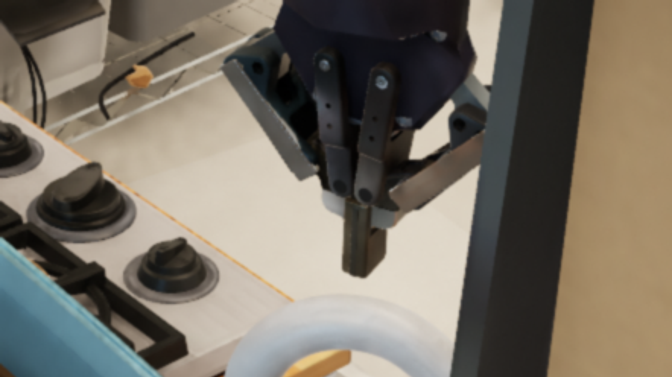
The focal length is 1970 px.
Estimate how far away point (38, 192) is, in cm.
111.7
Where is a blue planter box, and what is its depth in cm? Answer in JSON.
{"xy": [79, 351], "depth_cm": 75.3}
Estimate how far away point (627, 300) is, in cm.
48.3
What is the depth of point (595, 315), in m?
0.494
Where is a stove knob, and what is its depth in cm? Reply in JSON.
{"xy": [61, 202], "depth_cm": 107.6}
